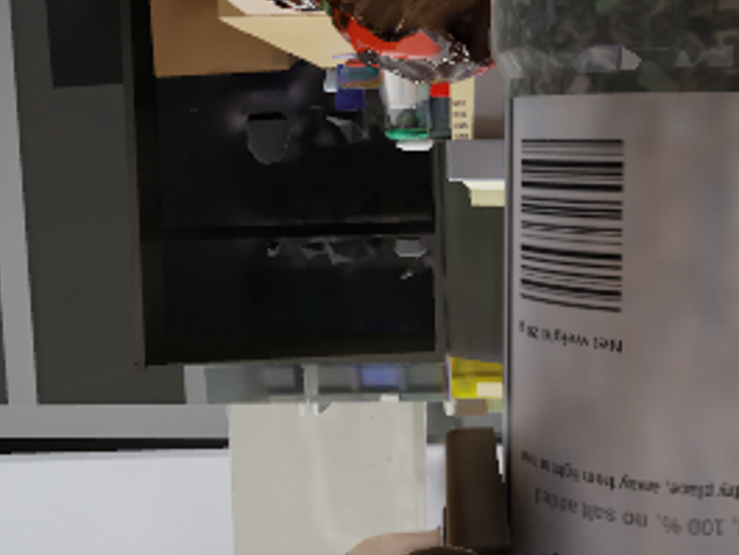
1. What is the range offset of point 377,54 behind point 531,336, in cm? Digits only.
28.1
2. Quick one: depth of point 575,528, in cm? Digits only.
13.2
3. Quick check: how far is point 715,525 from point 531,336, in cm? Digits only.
2.9
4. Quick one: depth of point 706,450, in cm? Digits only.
12.4
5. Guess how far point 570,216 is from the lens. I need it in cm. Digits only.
12.8
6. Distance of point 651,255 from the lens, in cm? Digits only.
12.3
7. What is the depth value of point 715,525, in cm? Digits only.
12.5
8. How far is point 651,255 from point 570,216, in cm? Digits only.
1.0
